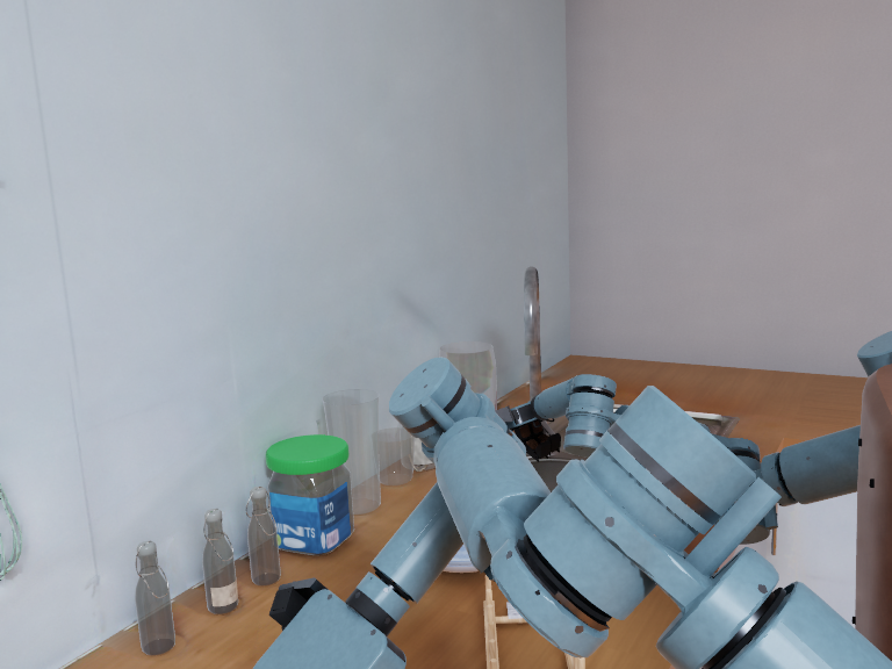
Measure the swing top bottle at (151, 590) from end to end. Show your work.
Real span ≈ 15.6 cm
Edge pixels: (145, 541), (159, 654)
Apparent span = √((159 − 145)² + (654 − 541)²) = 114 px
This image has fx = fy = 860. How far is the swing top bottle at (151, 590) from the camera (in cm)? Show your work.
Depth = focal length × real span / apparent span = 860 × 15.6 / 114 = 117.7 cm
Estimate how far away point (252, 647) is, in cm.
115.9
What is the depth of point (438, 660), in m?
1.110
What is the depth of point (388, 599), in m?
0.647
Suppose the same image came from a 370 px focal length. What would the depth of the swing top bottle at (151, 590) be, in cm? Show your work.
Depth = focal length × real span / apparent span = 370 × 15.6 / 114 = 50.6 cm
